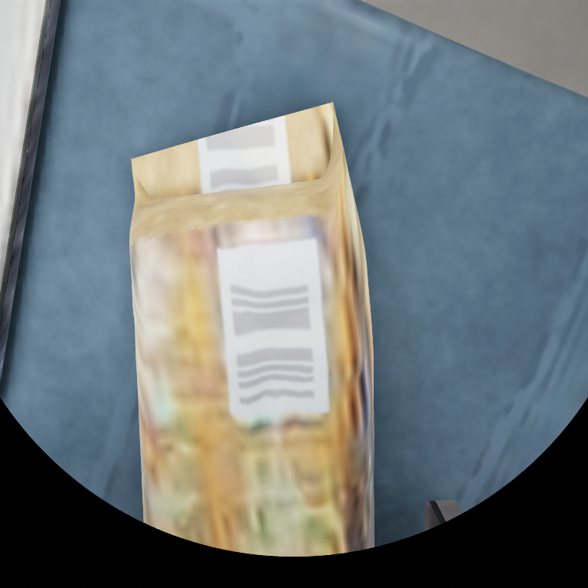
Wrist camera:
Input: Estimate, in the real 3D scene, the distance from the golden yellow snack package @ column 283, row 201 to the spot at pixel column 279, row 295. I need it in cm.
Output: I get 2.5 centimetres.
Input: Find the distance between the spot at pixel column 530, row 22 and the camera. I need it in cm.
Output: That's 88.8 centimetres.
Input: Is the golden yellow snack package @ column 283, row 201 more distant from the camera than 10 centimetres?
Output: yes
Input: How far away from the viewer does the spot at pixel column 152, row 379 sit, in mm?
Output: The depth is 150 millimetres.
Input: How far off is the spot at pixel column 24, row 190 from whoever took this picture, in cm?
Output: The spot at pixel column 24, row 190 sits about 17.5 centimetres away.
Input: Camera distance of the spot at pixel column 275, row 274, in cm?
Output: 14.5 centimetres.
